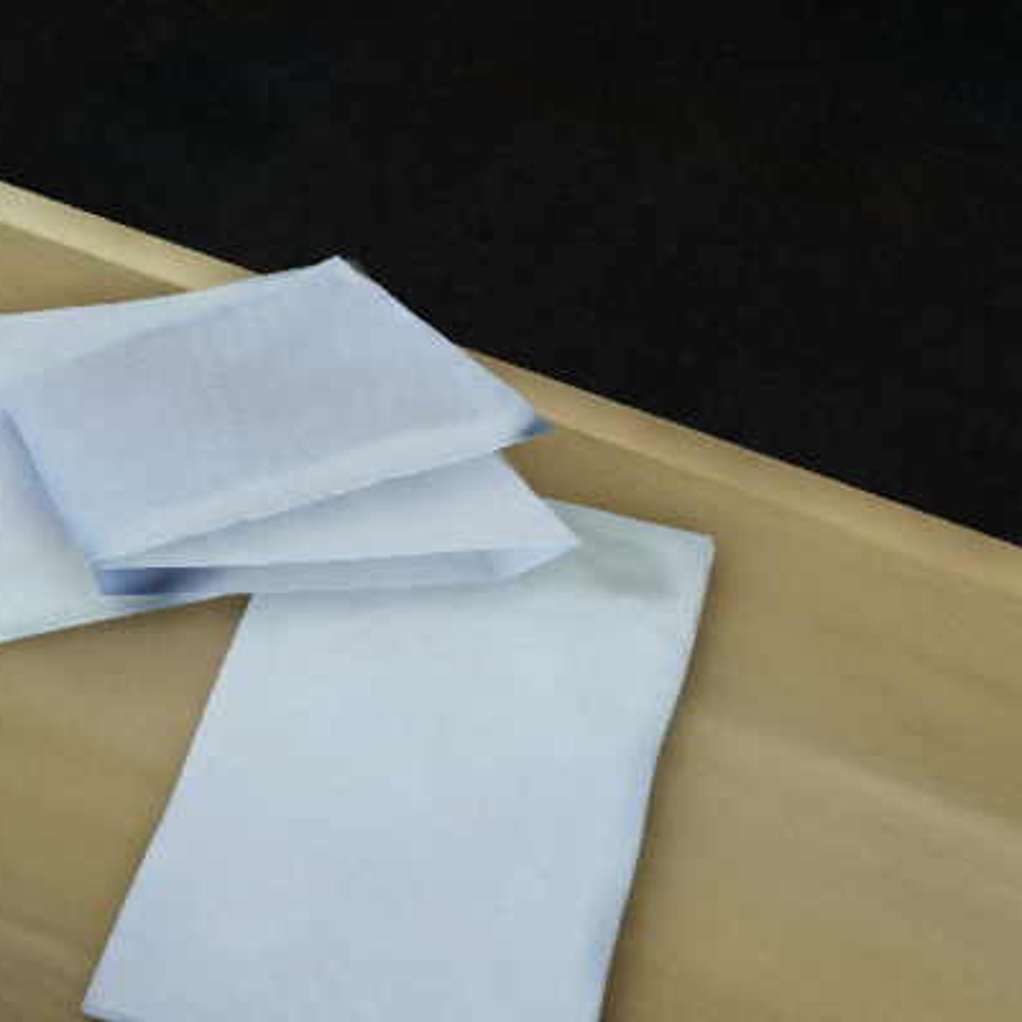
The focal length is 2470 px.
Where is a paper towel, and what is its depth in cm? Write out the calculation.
Position in the image: (190, 450)
Edges: (79, 547), (505, 385)
Apparent span = √((505 - 79)² + (547 - 385)²) = 456 px
Physical span ≈ 11.3 cm
Depth = focal length × physical span / apparent span = 2470 × 11.3 / 456 = 61.2 cm
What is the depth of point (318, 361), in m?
0.649
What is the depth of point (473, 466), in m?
0.632
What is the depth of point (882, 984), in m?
0.573
